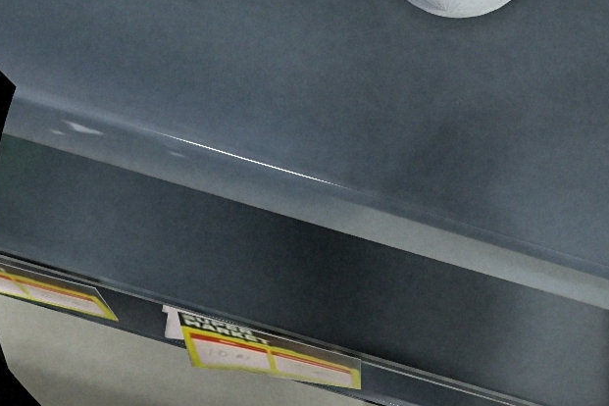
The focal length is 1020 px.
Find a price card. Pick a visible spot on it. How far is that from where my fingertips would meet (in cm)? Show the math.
Where the fingertips would meet: at (395, 359), depth ≈ 12.9 cm
Price card: at (209, 353), depth ≈ 59.1 cm
Ahead = object depth - fingertip depth = 59.1 - 12.9 = 46.2 cm
Right of the fingertips ≈ -13.0 cm
Down from the fingertips ≈ 7.1 cm
Straight-line distance = sqrt(ahead^2 + right^2 + down^2) = sqrt(46.2^2 + (-13.0)^2 + 7.1^2) = 48.5 cm
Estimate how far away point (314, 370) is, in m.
0.585
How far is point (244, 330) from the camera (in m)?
0.552
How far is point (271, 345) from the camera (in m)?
0.562
